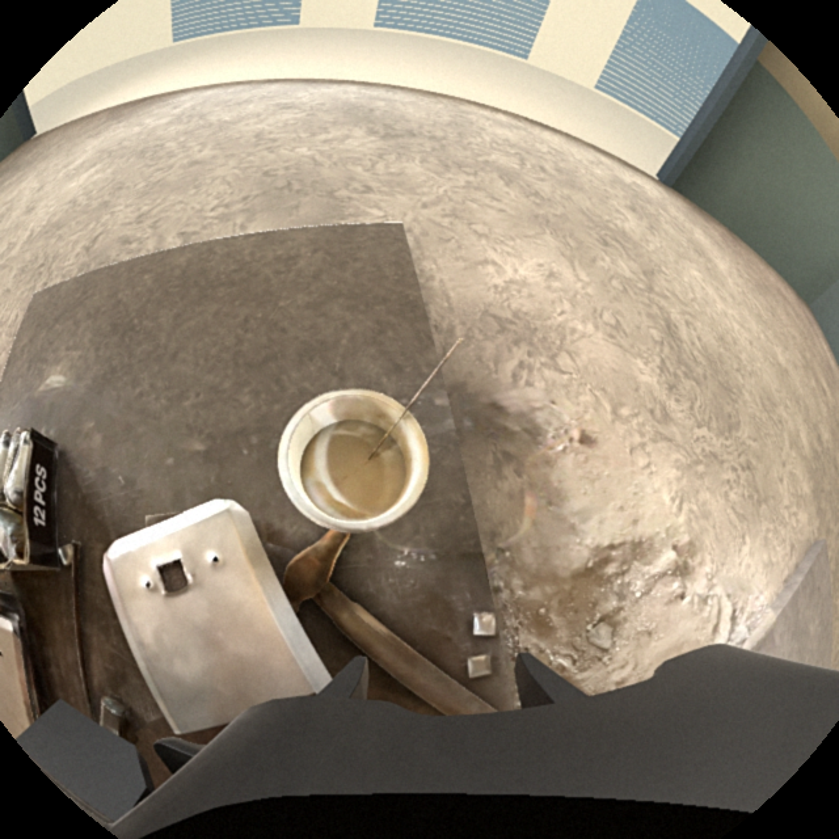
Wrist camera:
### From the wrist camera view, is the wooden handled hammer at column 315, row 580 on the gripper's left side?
yes

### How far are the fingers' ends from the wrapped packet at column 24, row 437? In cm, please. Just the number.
44.7

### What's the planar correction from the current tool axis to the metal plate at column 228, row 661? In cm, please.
left: 14.5 / down: 8.9

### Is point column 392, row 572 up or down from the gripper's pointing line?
down

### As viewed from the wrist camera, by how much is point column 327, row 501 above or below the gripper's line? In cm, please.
up: 1.4

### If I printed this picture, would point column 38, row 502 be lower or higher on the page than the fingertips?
higher

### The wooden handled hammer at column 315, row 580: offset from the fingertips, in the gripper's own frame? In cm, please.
left: 9.3 / down: 5.1 / forward: 15.2

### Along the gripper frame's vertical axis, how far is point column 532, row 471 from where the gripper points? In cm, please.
up: 0.6

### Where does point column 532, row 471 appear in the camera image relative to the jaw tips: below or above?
above

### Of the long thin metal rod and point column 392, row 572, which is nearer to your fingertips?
point column 392, row 572

